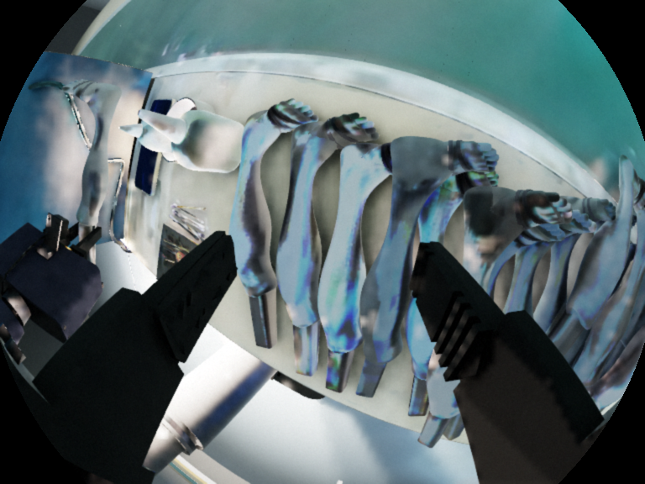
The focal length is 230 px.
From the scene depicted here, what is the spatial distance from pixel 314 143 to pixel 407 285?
132 mm

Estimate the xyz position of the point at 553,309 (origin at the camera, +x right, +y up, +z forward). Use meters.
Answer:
(0.194, -0.057, 0.121)

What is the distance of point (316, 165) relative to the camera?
0.609ft

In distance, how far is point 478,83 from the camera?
0.473 feet

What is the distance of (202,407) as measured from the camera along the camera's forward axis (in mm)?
365

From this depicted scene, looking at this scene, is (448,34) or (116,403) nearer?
(116,403)

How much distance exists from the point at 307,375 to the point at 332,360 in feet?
0.13

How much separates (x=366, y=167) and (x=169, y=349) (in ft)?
0.55

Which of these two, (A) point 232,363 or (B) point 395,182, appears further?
(A) point 232,363

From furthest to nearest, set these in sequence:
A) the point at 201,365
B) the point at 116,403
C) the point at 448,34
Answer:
1. the point at 201,365
2. the point at 448,34
3. the point at 116,403

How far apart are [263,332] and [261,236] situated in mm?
106

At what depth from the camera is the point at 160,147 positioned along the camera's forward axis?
21.5 centimetres

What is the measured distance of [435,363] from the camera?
133mm

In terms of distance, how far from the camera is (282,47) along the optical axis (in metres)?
0.20

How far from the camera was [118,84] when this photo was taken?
0.693ft

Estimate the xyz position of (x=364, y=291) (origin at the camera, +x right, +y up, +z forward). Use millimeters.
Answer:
(32, -37, 168)

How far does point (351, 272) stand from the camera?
0.587ft
